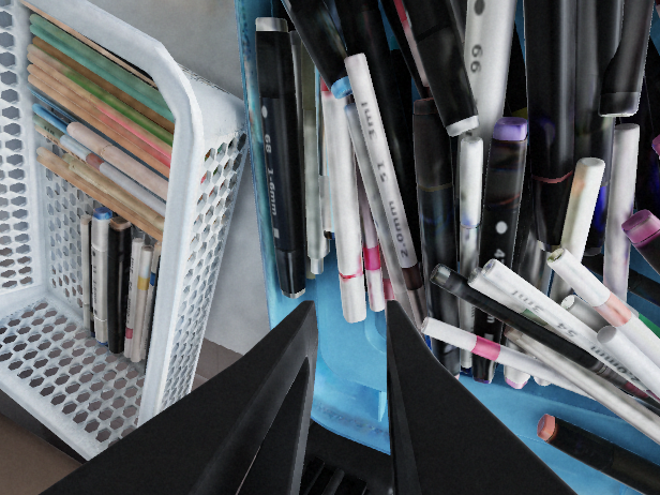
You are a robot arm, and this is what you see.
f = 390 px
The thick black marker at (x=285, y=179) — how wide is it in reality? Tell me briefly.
About 18 mm across.

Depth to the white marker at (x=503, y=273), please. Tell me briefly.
Close to 158 mm.

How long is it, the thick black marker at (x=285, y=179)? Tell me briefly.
Somewhere around 120 mm.

